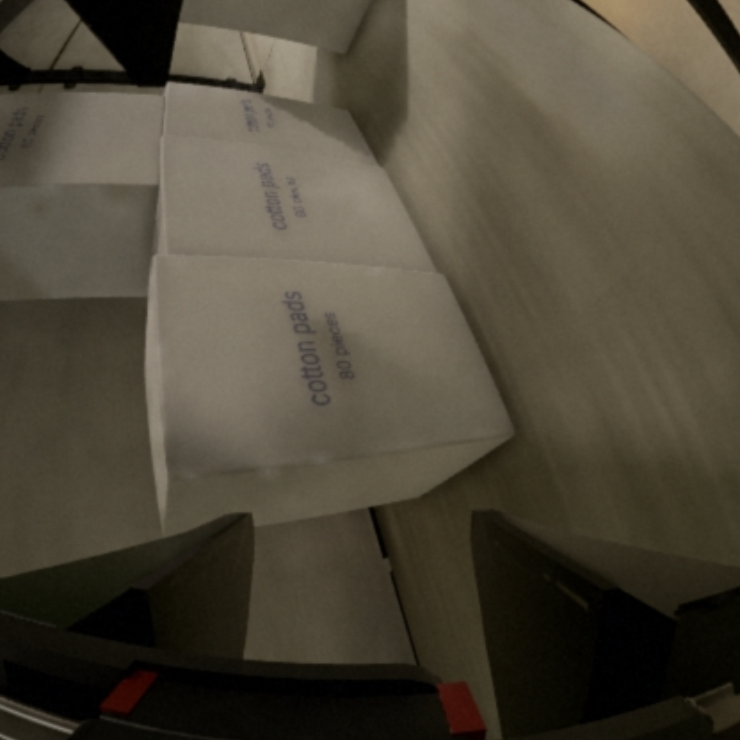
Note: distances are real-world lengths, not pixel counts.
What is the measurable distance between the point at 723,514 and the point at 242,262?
0.206 m

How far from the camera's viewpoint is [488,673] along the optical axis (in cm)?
21.2

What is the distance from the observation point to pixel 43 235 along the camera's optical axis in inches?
7.80

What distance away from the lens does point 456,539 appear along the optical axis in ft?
0.789

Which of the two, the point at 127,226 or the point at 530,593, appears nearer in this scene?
the point at 530,593

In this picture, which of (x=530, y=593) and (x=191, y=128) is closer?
(x=530, y=593)

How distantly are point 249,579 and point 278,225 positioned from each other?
0.166 metres

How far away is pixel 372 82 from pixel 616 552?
0.338m

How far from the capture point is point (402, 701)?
0.032 metres

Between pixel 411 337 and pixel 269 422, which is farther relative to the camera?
pixel 411 337

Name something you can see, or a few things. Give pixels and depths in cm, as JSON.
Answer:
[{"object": "white box", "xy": [61, 230], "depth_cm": 20.1}]

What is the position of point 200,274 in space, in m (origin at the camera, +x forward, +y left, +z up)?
(0.174, 0.067, 0.038)

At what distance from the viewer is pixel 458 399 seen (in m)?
0.197

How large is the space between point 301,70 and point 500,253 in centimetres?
36.3

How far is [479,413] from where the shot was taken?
198mm

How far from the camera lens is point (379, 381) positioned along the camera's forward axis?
184 mm

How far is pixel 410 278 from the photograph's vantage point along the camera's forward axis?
228 mm

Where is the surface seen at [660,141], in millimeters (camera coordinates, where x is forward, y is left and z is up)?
(131, -106, 83)
